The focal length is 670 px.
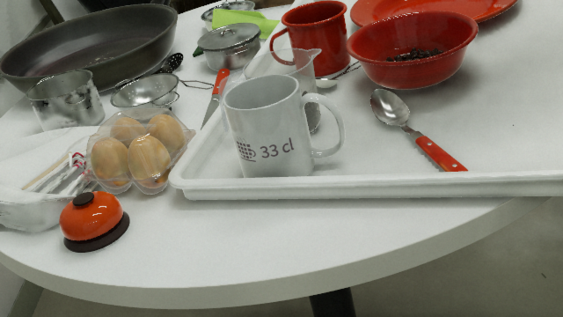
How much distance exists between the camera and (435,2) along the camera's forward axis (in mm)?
1073

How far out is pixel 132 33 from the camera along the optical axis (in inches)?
49.90

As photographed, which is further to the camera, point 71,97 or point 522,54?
point 71,97

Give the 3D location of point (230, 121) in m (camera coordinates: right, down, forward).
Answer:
(-0.051, -0.038, 0.681)

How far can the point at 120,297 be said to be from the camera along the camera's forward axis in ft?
2.082

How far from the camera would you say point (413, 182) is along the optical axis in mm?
621

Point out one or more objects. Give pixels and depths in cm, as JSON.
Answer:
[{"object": "spoon", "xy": [392, 105], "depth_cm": 78.5}, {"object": "steel pot", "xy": [69, 97], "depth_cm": 91.1}, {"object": "orange red desk bell", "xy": [96, 223], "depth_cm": 67.6}, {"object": "white mug", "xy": [274, 113], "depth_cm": 65.9}, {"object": "lidded metal cookware", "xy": [252, 29], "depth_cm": 104.4}, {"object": "red bowl", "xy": [449, 29], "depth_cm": 87.8}]

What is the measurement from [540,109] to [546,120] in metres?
0.025

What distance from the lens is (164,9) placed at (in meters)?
1.210

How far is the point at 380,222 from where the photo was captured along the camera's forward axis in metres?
0.625

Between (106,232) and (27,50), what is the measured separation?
65.1 centimetres

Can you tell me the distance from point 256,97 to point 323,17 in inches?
10.82

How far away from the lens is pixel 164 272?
2.062ft

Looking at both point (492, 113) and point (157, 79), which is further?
point (157, 79)

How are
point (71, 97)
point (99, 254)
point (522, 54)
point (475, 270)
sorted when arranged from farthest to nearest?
point (475, 270), point (71, 97), point (522, 54), point (99, 254)

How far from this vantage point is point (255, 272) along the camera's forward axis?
23.64 inches

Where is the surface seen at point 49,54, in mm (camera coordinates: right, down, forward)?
(-430, -193, 1241)

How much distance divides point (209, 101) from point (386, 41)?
0.259 meters
